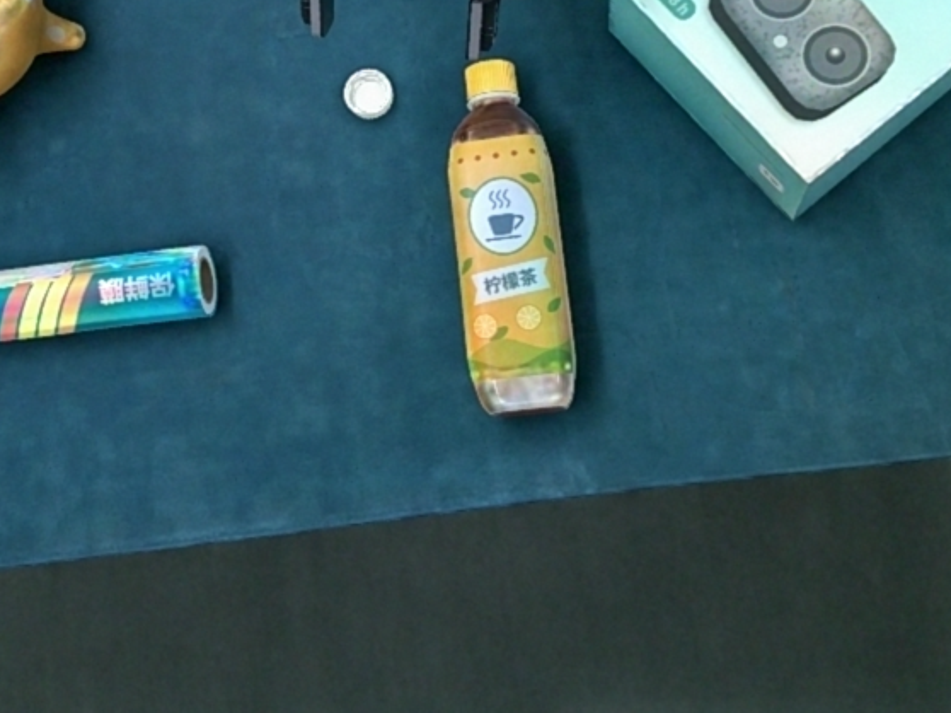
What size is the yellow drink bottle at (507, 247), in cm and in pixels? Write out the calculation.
Physical size: about 19.2 cm
Edge pixels: (489, 92), (528, 414)
Size in the image = sqrt((528 - 489)^2 + (414 - 92)^2) = 324 px
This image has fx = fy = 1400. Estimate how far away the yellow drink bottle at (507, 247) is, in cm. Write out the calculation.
Depth = focal length * physical size / size in the image = 1400 * 19.2 / 324 = 83.0 cm
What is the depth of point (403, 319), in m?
0.860
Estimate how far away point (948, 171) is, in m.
0.820
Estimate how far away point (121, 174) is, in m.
0.913
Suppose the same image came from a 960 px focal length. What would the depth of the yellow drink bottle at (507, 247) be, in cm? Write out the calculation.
Depth = focal length * physical size / size in the image = 960 * 19.2 / 324 = 56.9 cm
